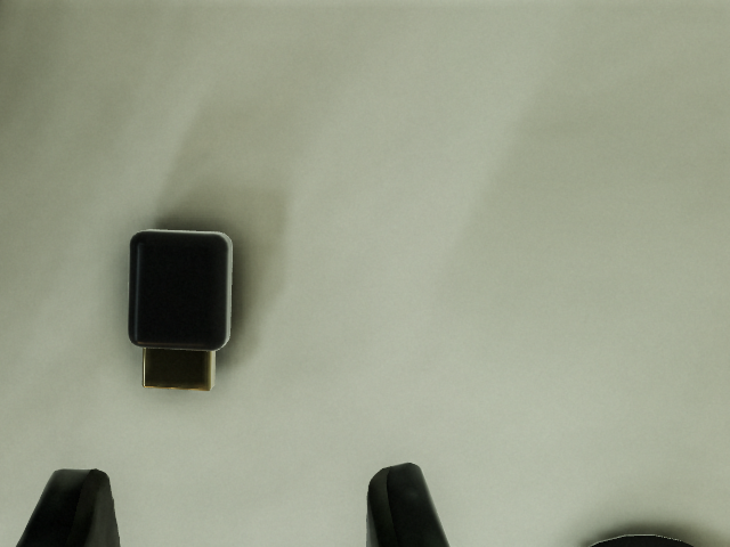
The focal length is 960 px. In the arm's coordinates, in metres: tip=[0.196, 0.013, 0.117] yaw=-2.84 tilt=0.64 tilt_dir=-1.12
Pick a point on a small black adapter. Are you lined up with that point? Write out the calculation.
Small black adapter: pixel (188, 299)
Where the gripper would land if lowered straight down: (286, 413)
Offset right in the image ≈ -0.015 m
Offset up in the image ≈ 0.022 m
Image right, in the arm's axes = (cos(yaw), sin(yaw)) = (cos(-2.84), sin(-2.84)) = (-0.955, -0.297)
Image up, in the arm's axes = (-sin(yaw), cos(yaw)) = (0.297, -0.955)
Move = offset right × image right + offset up × image up = -0.015 × (-0.955, -0.297) + 0.022 × (0.297, -0.955) = (0.021, -0.017) m
Target = tip + move = (0.196, 0.013) + (0.021, -0.017) = (0.217, -0.004) m
Length of the move = √(0.021² + (-0.017)²) = 0.027 m
Lined up (within 0.02 m)? 0.027 ≥ 0.02, so no
